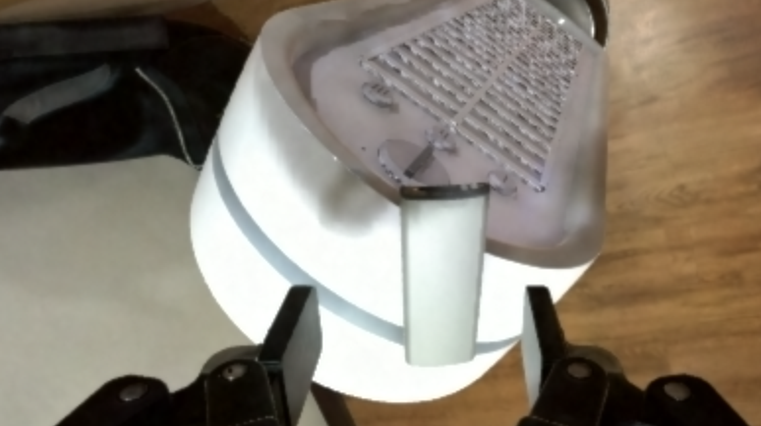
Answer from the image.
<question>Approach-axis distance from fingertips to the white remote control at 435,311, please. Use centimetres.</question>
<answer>Approximately 5.5 cm.</answer>
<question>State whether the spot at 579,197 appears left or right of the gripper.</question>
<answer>right</answer>
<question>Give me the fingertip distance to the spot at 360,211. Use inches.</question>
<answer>roughly 2.6 in</answer>
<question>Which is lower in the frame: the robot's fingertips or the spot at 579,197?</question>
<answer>The robot's fingertips.</answer>
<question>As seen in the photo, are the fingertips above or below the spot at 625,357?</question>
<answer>Above.</answer>
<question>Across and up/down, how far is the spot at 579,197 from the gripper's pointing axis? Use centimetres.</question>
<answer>Right 8.5 cm; down 2.9 cm.</answer>
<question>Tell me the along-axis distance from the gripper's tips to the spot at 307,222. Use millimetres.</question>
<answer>Roughly 68 mm.</answer>
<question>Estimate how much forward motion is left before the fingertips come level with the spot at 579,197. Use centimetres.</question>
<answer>Roughly 17.9 cm.</answer>
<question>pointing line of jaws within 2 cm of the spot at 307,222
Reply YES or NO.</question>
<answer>NO</answer>
